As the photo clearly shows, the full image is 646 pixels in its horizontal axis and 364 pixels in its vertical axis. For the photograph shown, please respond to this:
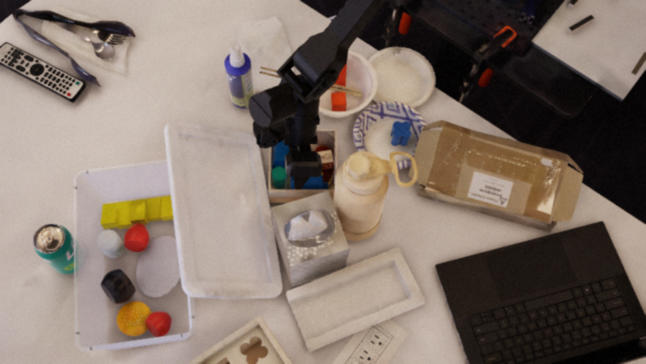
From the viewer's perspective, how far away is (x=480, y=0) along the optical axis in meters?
1.42

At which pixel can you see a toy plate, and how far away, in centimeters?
(155, 284), 130.8 centimeters

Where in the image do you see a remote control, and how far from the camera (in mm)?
(45,78), 1479 mm

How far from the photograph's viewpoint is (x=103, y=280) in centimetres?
129.0

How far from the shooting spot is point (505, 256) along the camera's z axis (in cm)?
136.1

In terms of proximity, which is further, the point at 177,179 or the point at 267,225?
the point at 267,225

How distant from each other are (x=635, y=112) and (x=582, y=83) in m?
1.14

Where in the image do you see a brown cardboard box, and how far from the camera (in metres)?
(510, 183), 1.362 metres

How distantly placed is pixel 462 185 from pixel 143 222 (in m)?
0.61

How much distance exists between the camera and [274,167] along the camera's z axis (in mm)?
1387

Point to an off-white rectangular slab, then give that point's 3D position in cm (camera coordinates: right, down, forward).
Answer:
(362, 297), at (7.2, 21.2, 132.4)

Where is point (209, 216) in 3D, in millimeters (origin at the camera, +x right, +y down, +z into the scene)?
(-203, 61, 1299)

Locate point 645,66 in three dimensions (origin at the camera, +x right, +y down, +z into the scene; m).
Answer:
(0.608, -0.216, 1.363)

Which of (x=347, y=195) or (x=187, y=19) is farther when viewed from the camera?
(x=187, y=19)

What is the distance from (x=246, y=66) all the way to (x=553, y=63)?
0.58 m

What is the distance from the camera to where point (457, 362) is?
1.29 metres

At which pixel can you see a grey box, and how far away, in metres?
(320, 237), 1.238 metres

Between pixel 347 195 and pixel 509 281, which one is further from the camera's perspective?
pixel 509 281

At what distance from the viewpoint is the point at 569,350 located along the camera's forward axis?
1.29 m

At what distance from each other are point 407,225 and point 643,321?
461 mm

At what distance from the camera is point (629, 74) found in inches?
53.37

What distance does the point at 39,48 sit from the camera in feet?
5.03
